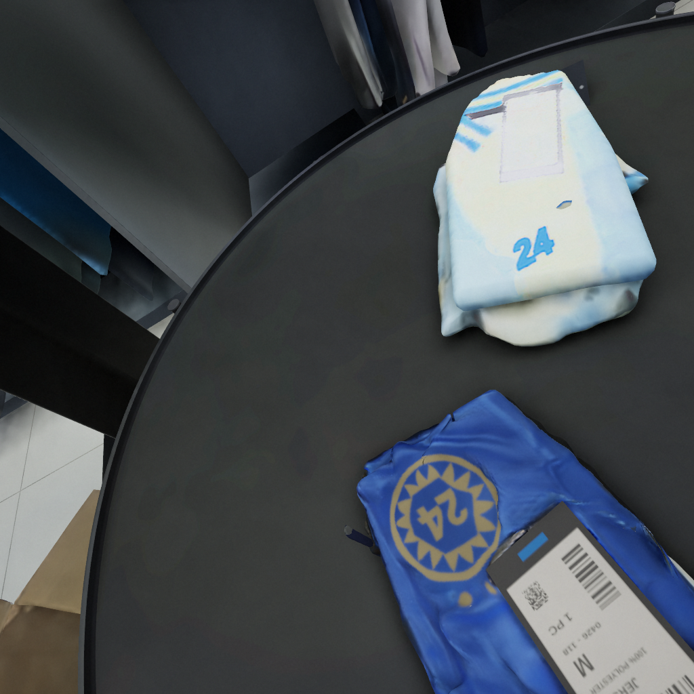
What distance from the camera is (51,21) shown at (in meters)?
1.003

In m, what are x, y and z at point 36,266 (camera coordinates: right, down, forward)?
(-0.506, -0.132, 0.716)

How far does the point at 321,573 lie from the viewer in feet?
0.962

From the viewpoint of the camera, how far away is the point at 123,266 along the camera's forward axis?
162.8cm

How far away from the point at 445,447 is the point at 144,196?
105.7cm

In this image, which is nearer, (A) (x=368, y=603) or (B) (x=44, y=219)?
(A) (x=368, y=603)

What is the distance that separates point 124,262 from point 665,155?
170.7 centimetres

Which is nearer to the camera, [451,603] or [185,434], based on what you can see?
[451,603]

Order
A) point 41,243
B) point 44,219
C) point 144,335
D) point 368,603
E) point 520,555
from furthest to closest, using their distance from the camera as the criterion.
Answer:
1. point 41,243
2. point 44,219
3. point 144,335
4. point 368,603
5. point 520,555

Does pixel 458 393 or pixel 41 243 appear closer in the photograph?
pixel 458 393

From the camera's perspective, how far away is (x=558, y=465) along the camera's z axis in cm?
24.0

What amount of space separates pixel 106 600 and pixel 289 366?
0.777 ft

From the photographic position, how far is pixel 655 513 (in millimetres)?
237

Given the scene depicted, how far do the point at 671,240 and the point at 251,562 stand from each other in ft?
1.241

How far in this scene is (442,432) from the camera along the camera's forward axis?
0.276 metres

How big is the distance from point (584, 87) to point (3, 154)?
145.9 centimetres

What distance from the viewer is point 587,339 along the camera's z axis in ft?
0.988

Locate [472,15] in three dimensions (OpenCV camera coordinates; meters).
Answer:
(0.388, -1.022, 1.356)

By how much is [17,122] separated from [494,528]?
97.5cm

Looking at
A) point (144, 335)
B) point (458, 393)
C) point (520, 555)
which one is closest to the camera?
point (520, 555)

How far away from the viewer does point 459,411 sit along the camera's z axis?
27.6 centimetres

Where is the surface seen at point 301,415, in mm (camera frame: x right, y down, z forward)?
(-38, 57, 366)

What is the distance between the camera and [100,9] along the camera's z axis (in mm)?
1278
